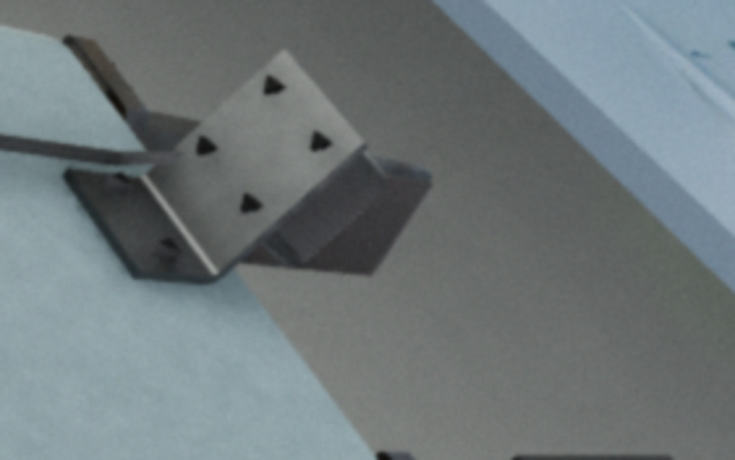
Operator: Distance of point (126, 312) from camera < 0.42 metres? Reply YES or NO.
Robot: YES
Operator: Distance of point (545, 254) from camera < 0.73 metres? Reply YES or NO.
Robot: NO
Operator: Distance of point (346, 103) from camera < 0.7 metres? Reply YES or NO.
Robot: NO
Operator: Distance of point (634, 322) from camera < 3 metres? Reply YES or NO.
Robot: YES
